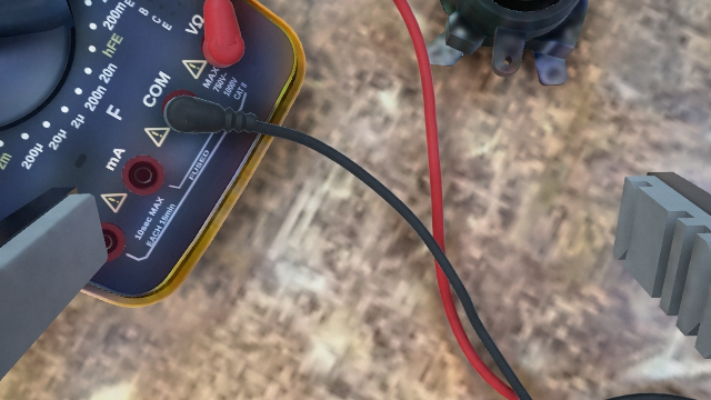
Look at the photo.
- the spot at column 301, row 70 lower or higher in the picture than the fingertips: higher
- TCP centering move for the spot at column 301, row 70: 16 millimeters to the left and 9 millimeters up
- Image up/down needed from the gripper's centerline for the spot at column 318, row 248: down
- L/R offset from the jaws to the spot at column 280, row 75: 21 millimeters to the left
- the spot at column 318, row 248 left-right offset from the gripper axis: 13 millimeters to the left
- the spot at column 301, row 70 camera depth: 150 millimeters
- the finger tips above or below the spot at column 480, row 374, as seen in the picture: above
